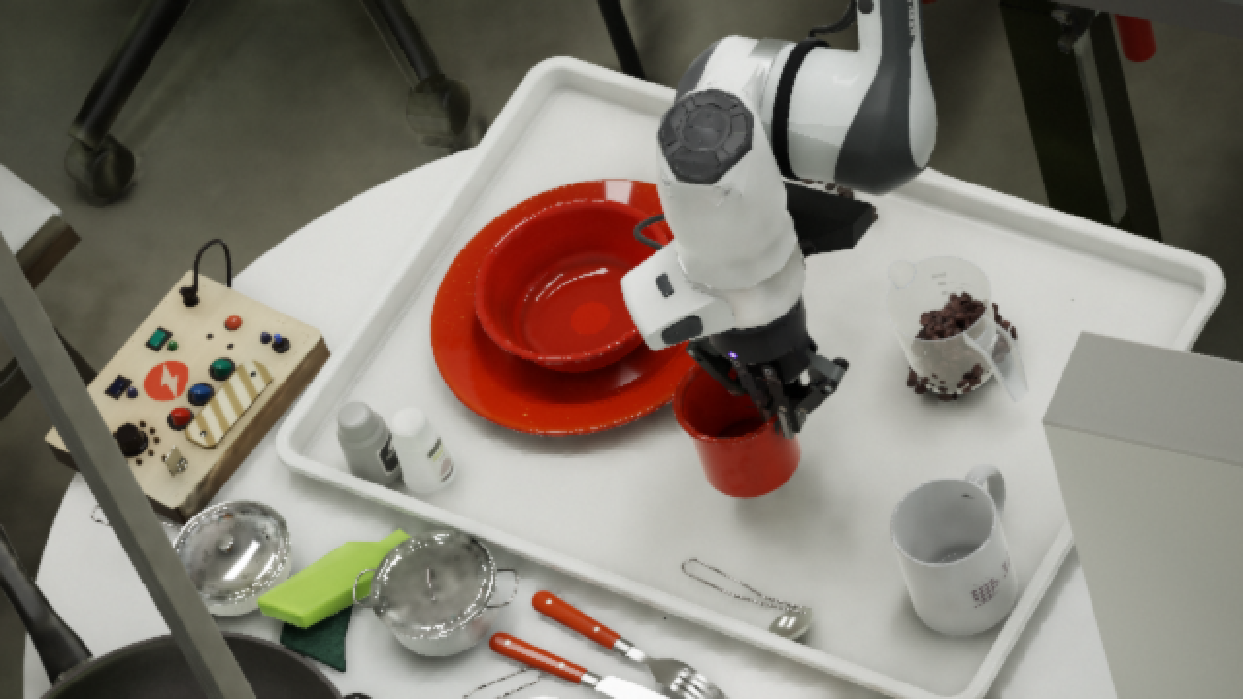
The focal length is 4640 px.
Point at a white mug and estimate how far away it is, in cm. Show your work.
Location: (946, 565)
Endpoints: (937, 477), (987, 628)
Size in the image = √((987 - 937)² + (628 - 477)²) = 159 px
Real size ≈ 12.1 cm
Depth = focal length × real size / size in the image = 4640 × 12.1 / 159 = 353.1 cm
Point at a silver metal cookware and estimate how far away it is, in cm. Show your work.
Location: (404, 591)
Endpoints: (371, 583), (492, 583)
Size in the image = 492 - 371 = 121 px
Real size ≈ 9.8 cm
Depth = focal length × real size / size in the image = 4640 × 9.8 / 121 = 375.8 cm
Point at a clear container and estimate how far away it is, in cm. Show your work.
Location: (931, 272)
Endpoints: (905, 352), (994, 314)
Size in the image = √((994 - 905)² + (352 - 314)²) = 97 px
Real size ≈ 7.5 cm
Depth = focal length × real size / size in the image = 4640 × 7.5 / 97 = 358.8 cm
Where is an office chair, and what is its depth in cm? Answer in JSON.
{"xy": [103, 179], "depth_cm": 492.6}
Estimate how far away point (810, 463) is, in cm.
361.7
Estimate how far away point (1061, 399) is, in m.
1.685
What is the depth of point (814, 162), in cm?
330.6
